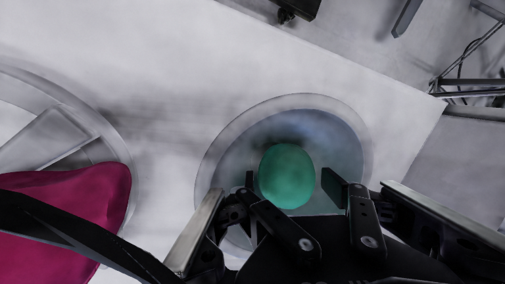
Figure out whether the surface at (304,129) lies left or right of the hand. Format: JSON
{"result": "right"}

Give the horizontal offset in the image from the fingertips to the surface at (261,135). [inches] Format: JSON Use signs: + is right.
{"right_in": -1.0}

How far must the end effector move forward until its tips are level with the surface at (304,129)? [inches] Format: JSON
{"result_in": 0.7}

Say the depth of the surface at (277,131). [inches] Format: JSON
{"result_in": 7.1}

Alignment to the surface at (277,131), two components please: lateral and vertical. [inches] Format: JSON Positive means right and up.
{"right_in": -0.3, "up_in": 1.7}

